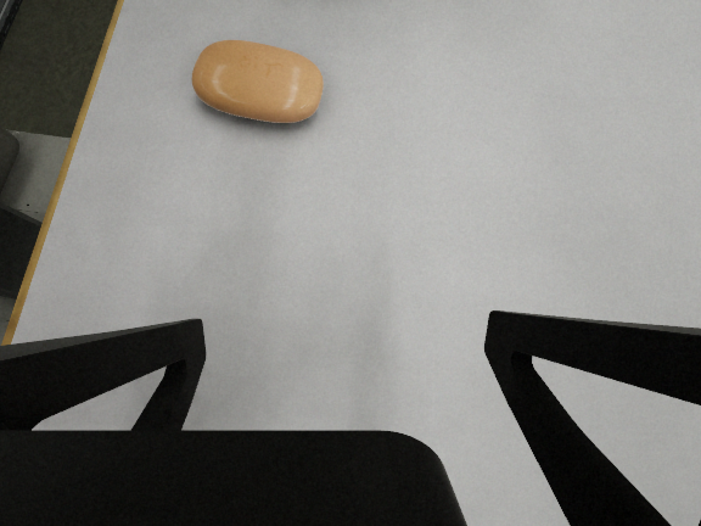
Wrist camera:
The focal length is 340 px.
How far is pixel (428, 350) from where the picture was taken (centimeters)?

20.7

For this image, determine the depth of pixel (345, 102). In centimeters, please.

25.0

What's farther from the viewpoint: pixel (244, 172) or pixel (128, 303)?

pixel (244, 172)

